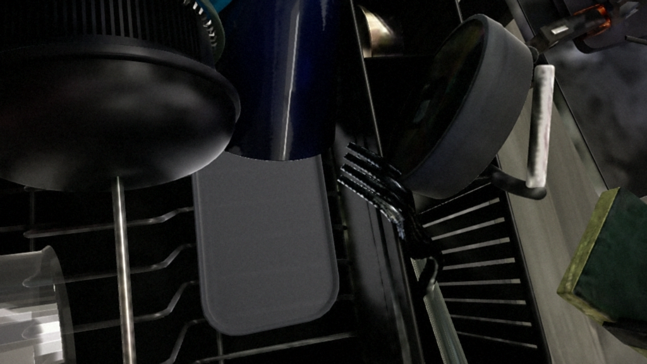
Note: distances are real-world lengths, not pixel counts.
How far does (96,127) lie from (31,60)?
0.025 m

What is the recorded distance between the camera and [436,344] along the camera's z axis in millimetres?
282

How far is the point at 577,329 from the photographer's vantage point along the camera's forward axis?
1298 millimetres

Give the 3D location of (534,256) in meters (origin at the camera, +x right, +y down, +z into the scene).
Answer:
(0.663, 0.234, 1.333)

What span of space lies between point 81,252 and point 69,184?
163 millimetres

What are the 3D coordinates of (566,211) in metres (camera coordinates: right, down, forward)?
(0.798, 0.097, 1.392)

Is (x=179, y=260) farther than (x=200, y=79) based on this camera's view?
Yes

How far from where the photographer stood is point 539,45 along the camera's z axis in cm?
41.3

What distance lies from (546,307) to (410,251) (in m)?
1.327

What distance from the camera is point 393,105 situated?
10.79 inches

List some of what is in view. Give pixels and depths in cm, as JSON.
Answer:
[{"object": "black fork", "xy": [409, 234], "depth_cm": 18.6}, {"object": "dark grey round kitchenware", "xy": [445, 134], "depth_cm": 15.6}, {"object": "long grey-green rod", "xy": [448, 345], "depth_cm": 19.8}]

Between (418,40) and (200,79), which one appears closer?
(200,79)

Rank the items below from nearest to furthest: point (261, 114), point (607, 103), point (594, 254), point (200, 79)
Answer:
point (200, 79) → point (261, 114) → point (594, 254) → point (607, 103)

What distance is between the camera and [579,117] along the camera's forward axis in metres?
0.430

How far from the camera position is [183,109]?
0.478 feet

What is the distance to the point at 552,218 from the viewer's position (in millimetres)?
1376

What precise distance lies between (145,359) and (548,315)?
1.318 m

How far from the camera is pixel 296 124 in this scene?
8.60 inches
